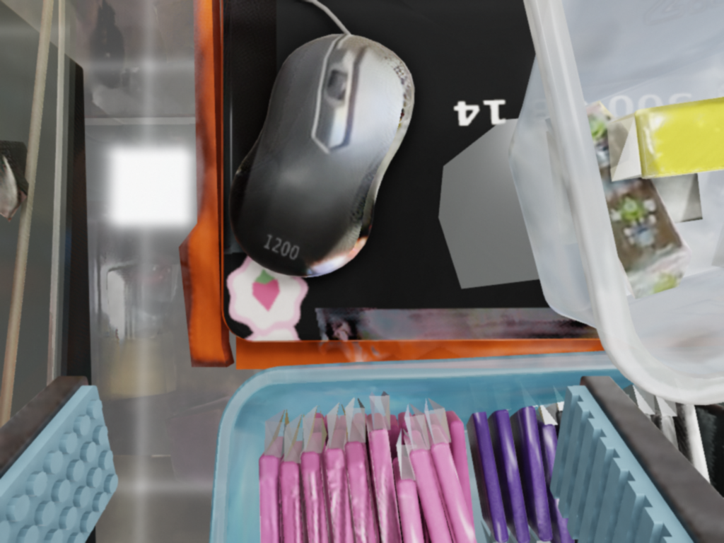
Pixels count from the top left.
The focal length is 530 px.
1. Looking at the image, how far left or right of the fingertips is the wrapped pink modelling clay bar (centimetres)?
3.1 cm to the right to line up with the wrapped pink modelling clay bar.
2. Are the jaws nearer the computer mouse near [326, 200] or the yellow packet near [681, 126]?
The computer mouse is the closer one.
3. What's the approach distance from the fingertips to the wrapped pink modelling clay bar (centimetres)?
Looks like 7.8 cm.
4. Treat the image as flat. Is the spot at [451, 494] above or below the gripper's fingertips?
In the image, the spot at [451, 494] is below the gripper's fingertips.
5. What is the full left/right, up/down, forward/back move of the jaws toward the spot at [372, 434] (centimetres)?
Head 0.9 cm to the right, 7.4 cm down and 8.4 cm forward.
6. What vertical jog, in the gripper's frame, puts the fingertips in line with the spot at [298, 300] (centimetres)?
The gripper's vertical error to the spot at [298, 300], expressed in its own frame, is 5.2 cm down.
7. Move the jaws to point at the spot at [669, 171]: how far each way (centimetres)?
It needs 14.4 cm to the right and 1.5 cm up.
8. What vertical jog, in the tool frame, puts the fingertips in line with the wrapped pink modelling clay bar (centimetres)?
It's 8.5 cm down.
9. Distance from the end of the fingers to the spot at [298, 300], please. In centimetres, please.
That's about 17.2 cm.
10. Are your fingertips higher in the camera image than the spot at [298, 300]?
No.
